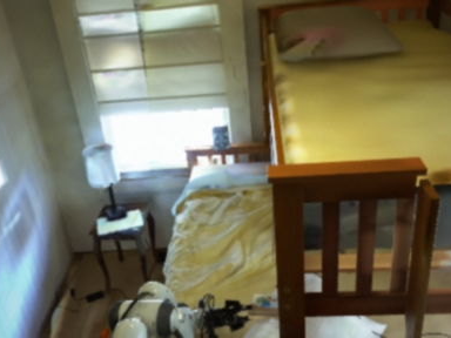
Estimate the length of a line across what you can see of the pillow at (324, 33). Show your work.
Real size ~ 54.5 cm
Endpoints: (275, 37), (387, 28)
Size in pixels = sqrt((387 - 275)**2 + (37 - 28)**2) = 112 px
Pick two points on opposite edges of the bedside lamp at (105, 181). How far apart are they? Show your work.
Real size ~ 21.0 cm
Endpoints: (89, 185), (119, 178)
Size in pixels = sqrt((119 - 89)**2 + (185 - 178)**2) = 31 px
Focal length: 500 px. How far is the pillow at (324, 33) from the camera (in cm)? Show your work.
Depth = focal length * real size / size in pixels = 500 * 54.5 / 112 = 243.3 cm
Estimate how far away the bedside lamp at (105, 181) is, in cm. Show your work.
Depth = focal length * real size / size in pixels = 500 * 21.0 / 31 = 338.7 cm
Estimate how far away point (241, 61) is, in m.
3.257
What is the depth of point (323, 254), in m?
1.302
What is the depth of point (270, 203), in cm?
291.5
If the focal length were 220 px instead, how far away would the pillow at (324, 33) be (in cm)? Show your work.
Depth = focal length * real size / size in pixels = 220 * 54.5 / 112 = 107.1 cm
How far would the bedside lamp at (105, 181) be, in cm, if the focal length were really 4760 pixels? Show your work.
Depth = focal length * real size / size in pixels = 4760 * 21.0 / 31 = 3224.5 cm
